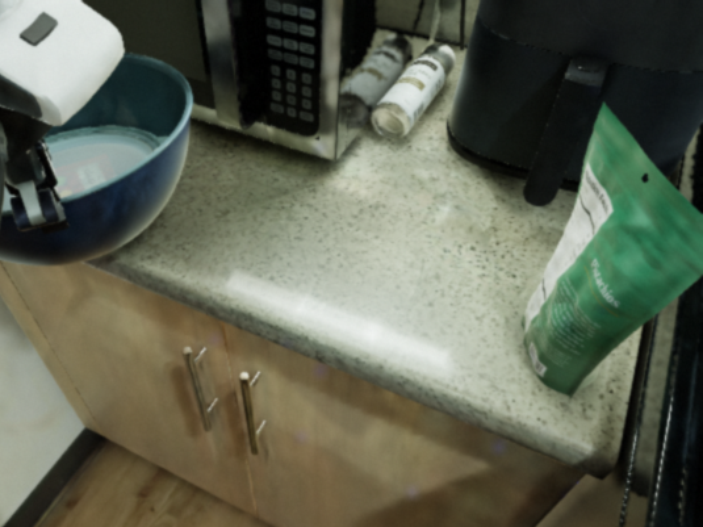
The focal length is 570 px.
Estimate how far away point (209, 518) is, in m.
1.311
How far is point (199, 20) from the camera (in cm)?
62.2
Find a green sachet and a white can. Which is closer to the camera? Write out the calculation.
Green sachet: at (612, 289), depth ≈ 40.9 cm
White can: at (411, 105), depth ≈ 70.8 cm
Compare the depths: 40.9 < 70.8
Closer: green sachet
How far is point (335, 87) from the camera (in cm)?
60.4
